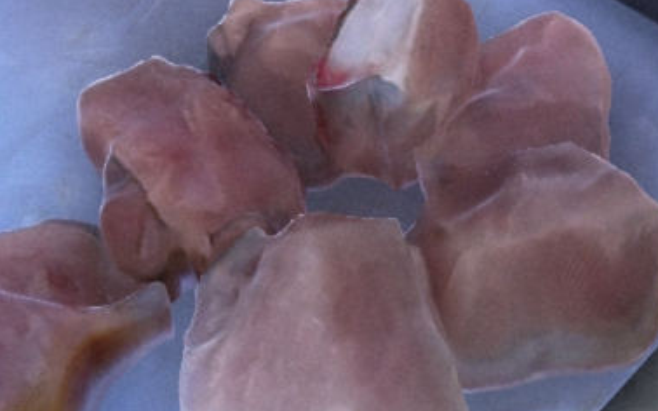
the white topped chicken chunk at pixel x=382, y=37 observed depth: 12 cm
the square pink chicken chunk at pixel x=291, y=370 observed depth: 10 cm
the spot at pixel x=634, y=63 observed depth: 15 cm
the spot at pixel x=314, y=345 observed depth: 10 cm
the spot at pixel x=194, y=246 observed depth: 12 cm
